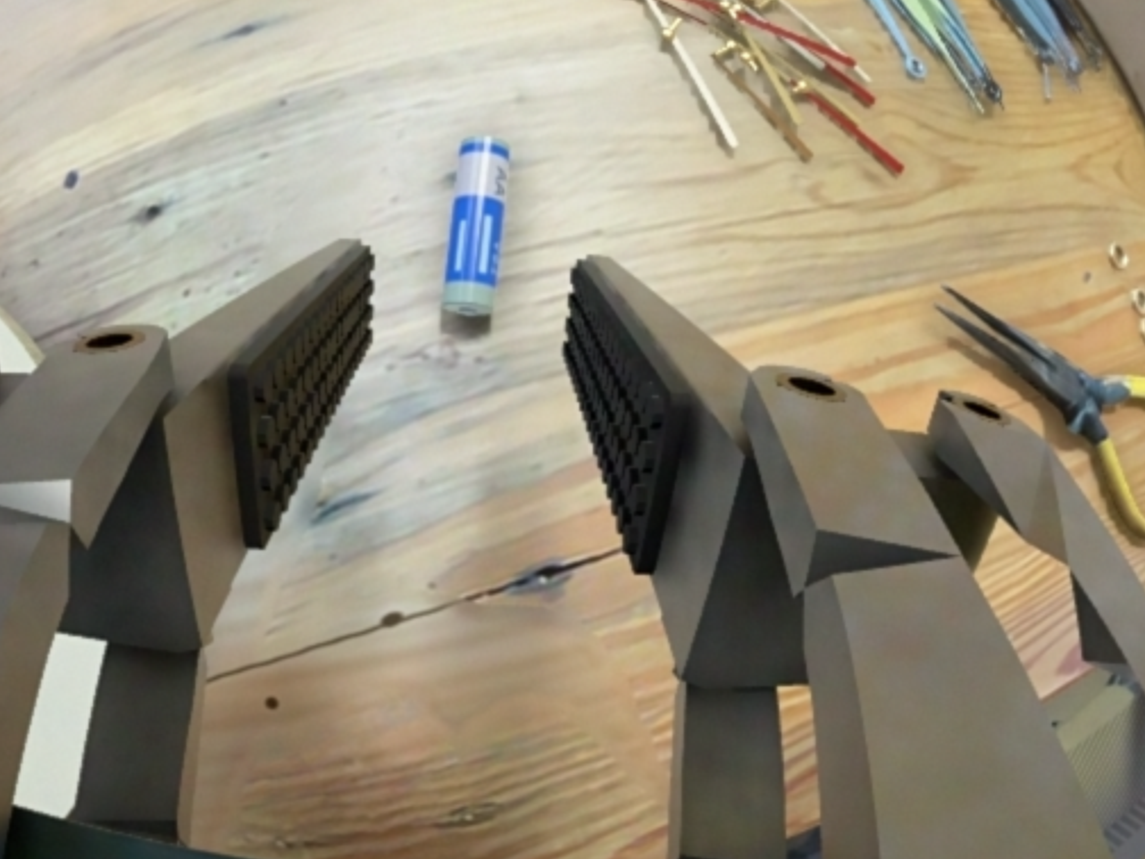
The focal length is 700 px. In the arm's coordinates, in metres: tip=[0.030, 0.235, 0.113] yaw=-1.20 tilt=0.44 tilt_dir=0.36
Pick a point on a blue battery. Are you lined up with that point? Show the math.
Blue battery: pixel (482, 217)
Spot straight below the gripper: (468, 346)
Gap right in the image ≈ 0.001 m
Gap up in the image ≈ 0.033 m
Image right, in the arm's axes = (cos(yaw), sin(yaw)) = (cos(-1.20), sin(-1.20)) = (0.362, -0.932)
Image up, in the arm's axes = (-sin(yaw), cos(yaw)) = (0.932, 0.362)
Move = gap right * image right + gap up * image up = 0.001 * (0.362, -0.932) + 0.033 * (0.932, 0.362) = (0.031, 0.011) m
Target = tip + move = (0.030, 0.235) + (0.031, 0.011) = (0.061, 0.246) m
Length of the move = sqrt(0.031^2 + 0.011^2) = 0.033 m
Lined up (within 0.02 m)? 0.033 >= 0.02, so no
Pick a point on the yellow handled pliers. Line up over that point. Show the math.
Yellow handled pliers: pixel (1087, 412)
Spot straight below the gripper: (468, 346)
Gap right in the image ≈ 0.221 m
Gap up in the image ≈ 0.002 m
Image right, in the arm's axes = (cos(yaw), sin(yaw)) = (cos(-1.20), sin(-1.20)) = (0.362, -0.932)
Image up, in the arm's axes = (-sin(yaw), cos(yaw)) = (0.932, 0.362)
Move = gap right * image right + gap up * image up = 0.221 * (0.362, -0.932) + 0.002 * (0.932, 0.362) = (0.082, -0.205) m
Target = tip + move = (0.030, 0.235) + (0.082, -0.205) = (0.112, 0.030) m
Length of the move = sqrt(0.082^2 + (-0.205)^2) = 0.221 m
Already lined up (within 0.02 m)? 0.221 >= 0.02, so no
